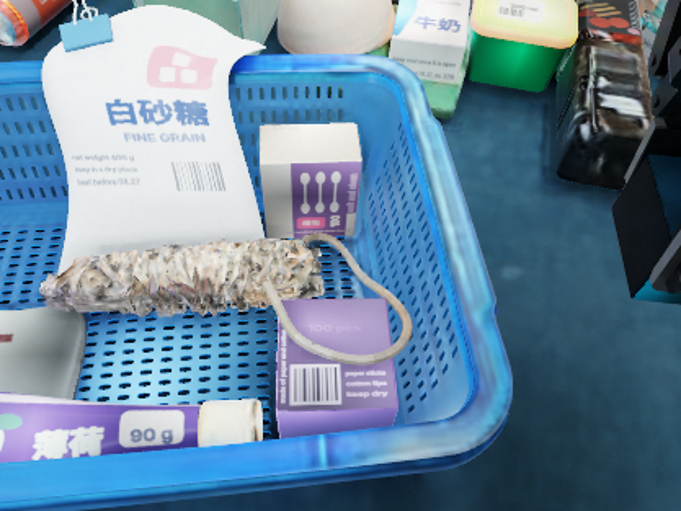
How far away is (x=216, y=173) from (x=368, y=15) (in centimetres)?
25.5

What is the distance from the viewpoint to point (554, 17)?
0.506 m

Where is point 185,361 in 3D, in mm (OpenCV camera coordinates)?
(-98, 67, 359)

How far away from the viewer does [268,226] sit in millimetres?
406

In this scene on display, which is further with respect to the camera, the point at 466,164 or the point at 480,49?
the point at 480,49

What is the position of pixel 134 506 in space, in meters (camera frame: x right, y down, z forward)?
(-0.113, 0.138, 0.312)

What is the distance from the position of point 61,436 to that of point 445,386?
0.204m

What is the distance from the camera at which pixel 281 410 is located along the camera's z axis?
0.297 meters

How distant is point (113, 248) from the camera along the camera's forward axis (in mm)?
385

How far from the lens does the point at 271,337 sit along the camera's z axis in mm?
371

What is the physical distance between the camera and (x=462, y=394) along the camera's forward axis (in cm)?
26.6

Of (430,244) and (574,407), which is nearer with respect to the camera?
(430,244)

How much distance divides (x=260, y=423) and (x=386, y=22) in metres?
0.395

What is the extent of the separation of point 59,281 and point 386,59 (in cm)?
25.1

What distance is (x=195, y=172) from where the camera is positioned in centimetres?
36.3

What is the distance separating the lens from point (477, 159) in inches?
19.09

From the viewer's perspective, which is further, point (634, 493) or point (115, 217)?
point (115, 217)
